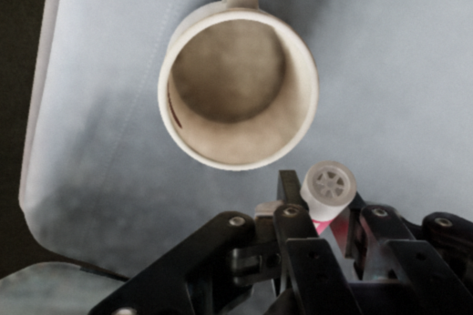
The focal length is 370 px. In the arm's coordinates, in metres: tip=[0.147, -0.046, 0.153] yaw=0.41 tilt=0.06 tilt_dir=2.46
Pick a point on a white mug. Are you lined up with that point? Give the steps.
White mug: pixel (266, 87)
Going straight down, the gripper lands at: (279, 121)
Error right in the image: about -0.012 m
Error up in the image: about 0.027 m
Image right, in the arm's axes = (cos(yaw), sin(yaw)) = (cos(0.41), sin(0.41)) = (0.917, 0.399)
Image up, in the arm's axes = (-sin(yaw), cos(yaw)) = (-0.399, 0.917)
Move = error right * image right + error up * image up = -0.012 * (0.917, 0.399) + 0.027 * (-0.399, 0.917) = (-0.022, 0.020) m
New position = tip + move = (0.147, -0.046) + (-0.022, 0.020) = (0.125, -0.026) m
Distance to move = sqrt((-0.022)^2 + 0.020^2) = 0.030 m
Lined up (within 0.02 m)? 0.030 >= 0.02, so no
